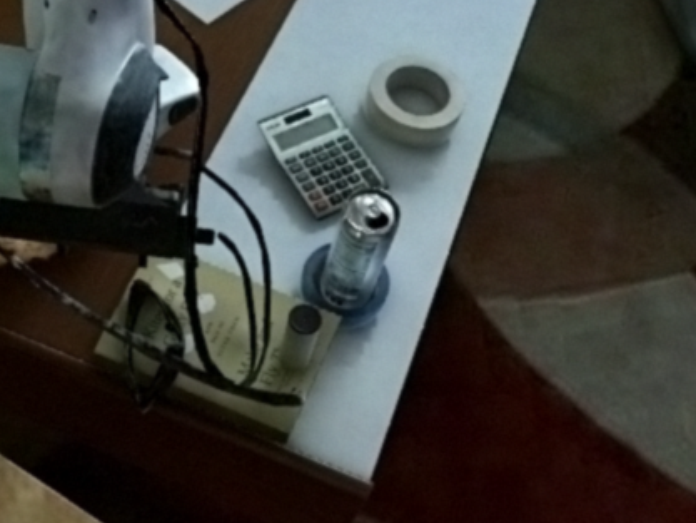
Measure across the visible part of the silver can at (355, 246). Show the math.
Real size ≈ 5.6 cm
Edges: (332, 239), (387, 256)
Apparent size = √((387 - 332)² + (256 - 239)²) = 58 px
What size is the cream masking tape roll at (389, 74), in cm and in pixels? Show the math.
Real size ≈ 11.5 cm
Edges: (368, 83), (458, 119)
Apparent size = √((458 - 368)² + (119 - 83)²) = 97 px
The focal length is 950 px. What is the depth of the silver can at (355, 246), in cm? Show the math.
Depth = focal length × real size / apparent size = 950 × 5.6 / 58 = 91.7 cm
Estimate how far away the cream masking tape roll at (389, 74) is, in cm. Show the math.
Depth = focal length × real size / apparent size = 950 × 11.5 / 97 = 112.6 cm
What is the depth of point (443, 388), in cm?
143.1
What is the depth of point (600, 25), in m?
1.887
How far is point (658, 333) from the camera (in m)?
1.524
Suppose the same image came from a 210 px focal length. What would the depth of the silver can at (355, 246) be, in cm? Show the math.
Depth = focal length × real size / apparent size = 210 × 5.6 / 58 = 20.3 cm
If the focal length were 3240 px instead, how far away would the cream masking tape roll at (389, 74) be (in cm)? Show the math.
Depth = focal length × real size / apparent size = 3240 × 11.5 / 97 = 384.1 cm
